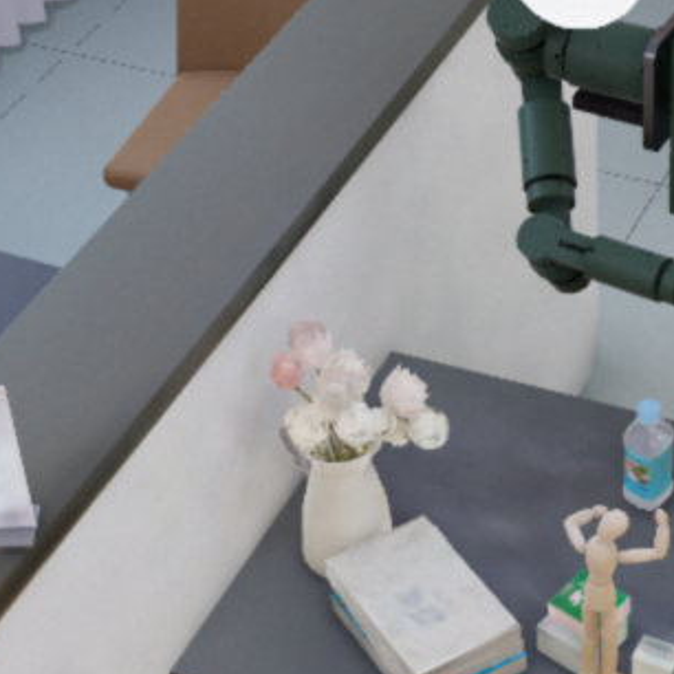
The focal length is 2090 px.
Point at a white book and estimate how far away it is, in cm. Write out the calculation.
Pixel: (399, 578)
Edge pixels: (374, 638), (466, 565)
Size in pixels = √((466 - 374)² + (638 - 565)²) = 117 px
Physical size ≈ 15.7 cm
Depth = focal length × physical size / size in pixels = 2090 × 15.7 / 117 = 280.5 cm
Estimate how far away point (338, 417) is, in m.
2.634
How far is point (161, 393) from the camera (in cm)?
254.0
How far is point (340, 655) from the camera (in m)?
2.733
